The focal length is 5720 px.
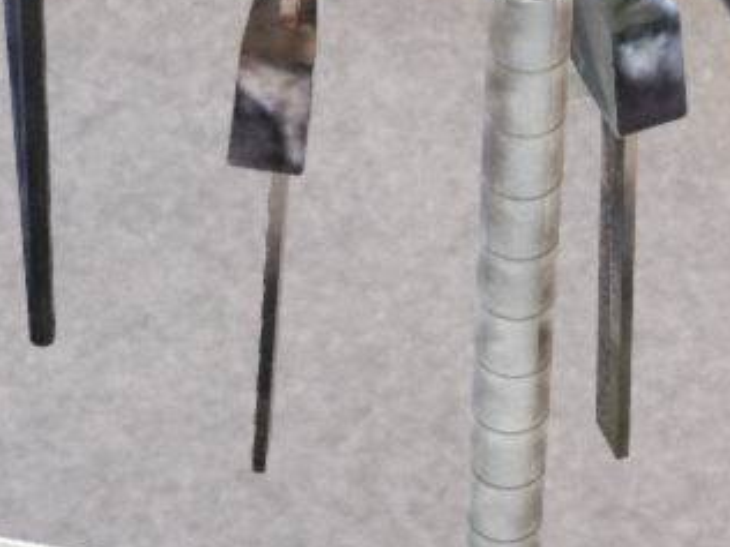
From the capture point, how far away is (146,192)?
256.2cm

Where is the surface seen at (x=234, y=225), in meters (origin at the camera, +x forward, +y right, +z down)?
(2.551, -0.058, -0.022)

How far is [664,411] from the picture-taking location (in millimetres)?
2487

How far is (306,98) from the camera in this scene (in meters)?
1.641

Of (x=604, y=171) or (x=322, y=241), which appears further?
(x=322, y=241)

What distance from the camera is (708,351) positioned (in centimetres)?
250.8

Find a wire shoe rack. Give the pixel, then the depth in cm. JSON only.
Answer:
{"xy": [511, 185], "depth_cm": 150.9}

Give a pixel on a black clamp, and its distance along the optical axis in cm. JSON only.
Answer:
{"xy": [259, 128], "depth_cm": 165.0}

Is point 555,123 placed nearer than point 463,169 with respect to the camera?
Yes

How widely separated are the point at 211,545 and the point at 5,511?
90 mm

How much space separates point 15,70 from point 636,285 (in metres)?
0.550

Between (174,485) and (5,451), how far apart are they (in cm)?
7.5

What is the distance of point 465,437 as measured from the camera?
2.477 metres

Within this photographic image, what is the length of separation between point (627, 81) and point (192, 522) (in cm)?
82.3

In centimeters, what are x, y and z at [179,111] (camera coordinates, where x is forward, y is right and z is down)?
(259.2, -8.4, -7.3)

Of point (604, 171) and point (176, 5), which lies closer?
point (604, 171)

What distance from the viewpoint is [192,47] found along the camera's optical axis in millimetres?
2617

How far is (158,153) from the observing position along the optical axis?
2576mm

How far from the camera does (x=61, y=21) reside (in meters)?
2.626
